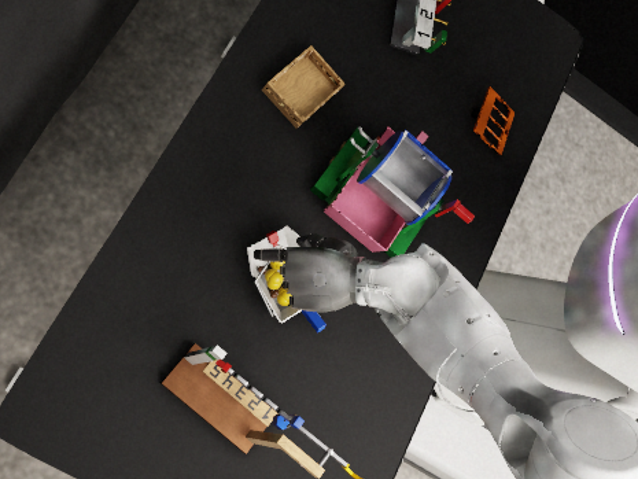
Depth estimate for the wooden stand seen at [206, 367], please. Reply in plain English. Its depth is about 1.17 m.
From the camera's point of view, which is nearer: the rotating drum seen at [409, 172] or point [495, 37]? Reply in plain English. The rotating drum seen at [409, 172] is closer to the camera.
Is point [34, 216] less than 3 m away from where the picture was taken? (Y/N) Y
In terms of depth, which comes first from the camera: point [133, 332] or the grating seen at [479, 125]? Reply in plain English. Point [133, 332], I think.
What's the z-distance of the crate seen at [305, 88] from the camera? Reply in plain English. About 1.34 m.
